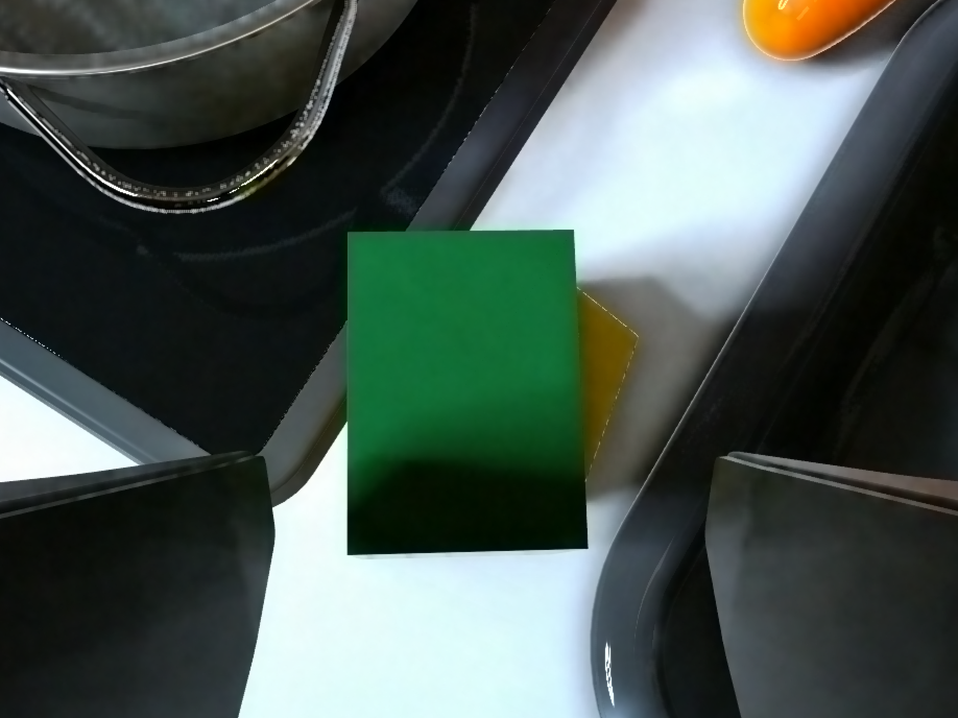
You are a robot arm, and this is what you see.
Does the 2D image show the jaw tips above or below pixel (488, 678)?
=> above
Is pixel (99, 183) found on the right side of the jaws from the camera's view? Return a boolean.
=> false
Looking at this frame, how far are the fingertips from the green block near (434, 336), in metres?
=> about 0.023 m
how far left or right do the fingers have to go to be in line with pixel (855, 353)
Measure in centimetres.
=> right 8.1 cm
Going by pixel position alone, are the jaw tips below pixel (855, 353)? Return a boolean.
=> true
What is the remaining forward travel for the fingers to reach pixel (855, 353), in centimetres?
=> about 12.6 cm
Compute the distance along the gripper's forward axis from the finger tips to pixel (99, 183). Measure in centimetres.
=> about 6.6 cm
